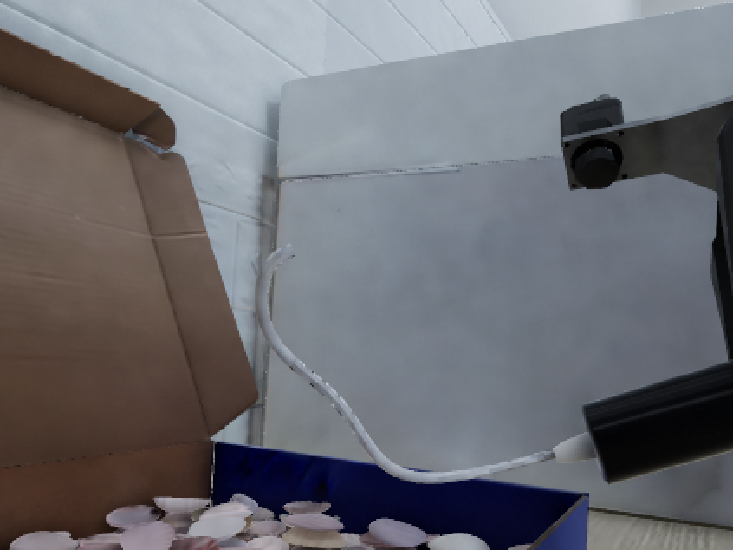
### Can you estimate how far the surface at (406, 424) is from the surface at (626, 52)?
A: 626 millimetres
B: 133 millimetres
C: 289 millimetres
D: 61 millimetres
C

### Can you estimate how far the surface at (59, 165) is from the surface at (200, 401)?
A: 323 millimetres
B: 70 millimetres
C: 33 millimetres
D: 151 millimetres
D

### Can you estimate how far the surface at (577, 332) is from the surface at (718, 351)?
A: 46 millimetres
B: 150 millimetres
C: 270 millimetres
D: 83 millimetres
D

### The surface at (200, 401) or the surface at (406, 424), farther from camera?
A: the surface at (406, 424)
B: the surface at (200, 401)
A

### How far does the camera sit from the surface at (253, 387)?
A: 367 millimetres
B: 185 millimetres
A

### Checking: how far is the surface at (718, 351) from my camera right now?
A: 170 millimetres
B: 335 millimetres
B

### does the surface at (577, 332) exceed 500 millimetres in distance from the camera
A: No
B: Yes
A

